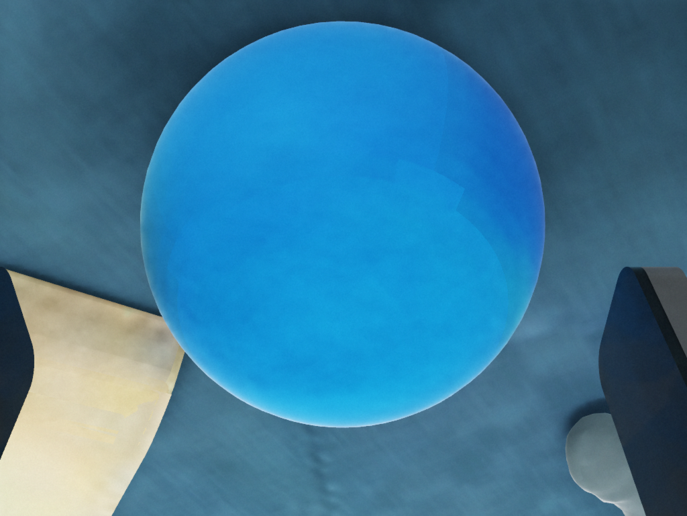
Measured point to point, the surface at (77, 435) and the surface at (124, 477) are 0.6 in apart.
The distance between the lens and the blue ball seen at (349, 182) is 3.9 in.
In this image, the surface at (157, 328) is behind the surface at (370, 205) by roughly 3.1 in.
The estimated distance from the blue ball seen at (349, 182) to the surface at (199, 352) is 1.4 in.
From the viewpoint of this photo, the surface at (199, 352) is 4.5 in away.
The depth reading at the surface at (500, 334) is 4.5 in.
